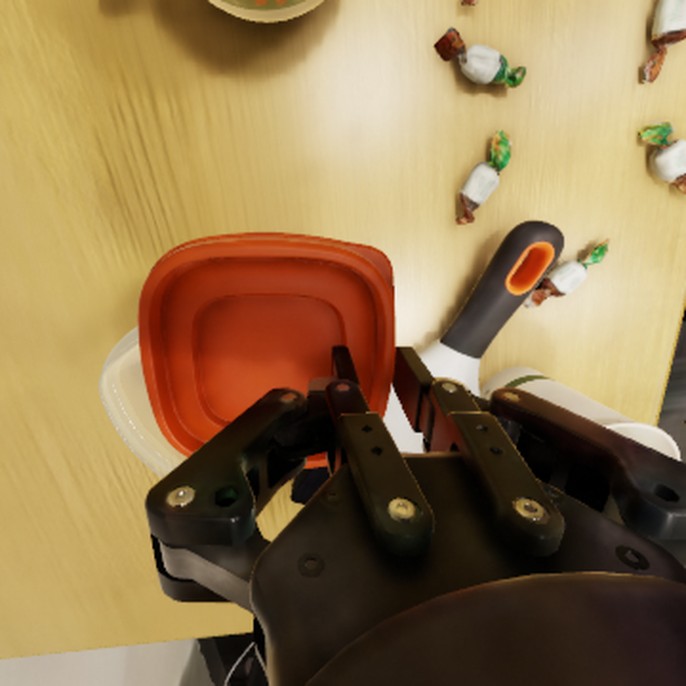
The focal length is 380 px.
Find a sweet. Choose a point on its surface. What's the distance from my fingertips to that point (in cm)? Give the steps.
Where the fingertips would meet: pixel (371, 365), depth ≈ 17.4 cm
Sweet: pixel (484, 60), depth ≈ 22.5 cm
Forward = object depth − fingertip depth = 22.5 − 17.4 = 5.1 cm
Right of the fingertips ≈ 7.6 cm
Down from the fingertips ≈ -17.8 cm
Straight-line distance = √(forward² + right² + down²) = √(5.1² + 7.6² + (-17.8)²) = 20.0 cm
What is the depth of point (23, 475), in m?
0.351
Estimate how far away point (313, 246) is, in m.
0.147
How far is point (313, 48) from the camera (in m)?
0.236
